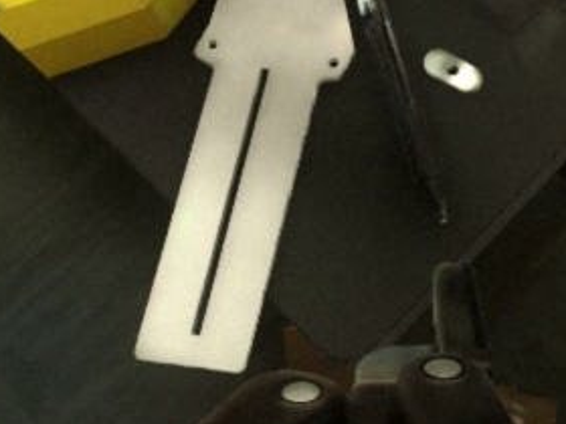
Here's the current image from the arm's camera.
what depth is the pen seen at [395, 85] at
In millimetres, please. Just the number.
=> 342
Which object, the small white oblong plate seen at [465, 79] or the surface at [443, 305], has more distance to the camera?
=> small white oblong plate seen at [465, 79]
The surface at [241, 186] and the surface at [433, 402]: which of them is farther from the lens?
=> surface at [241, 186]
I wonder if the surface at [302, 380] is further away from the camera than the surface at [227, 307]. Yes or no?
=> No.
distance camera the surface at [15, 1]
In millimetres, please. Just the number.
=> 336
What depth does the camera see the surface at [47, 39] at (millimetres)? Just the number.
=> 360
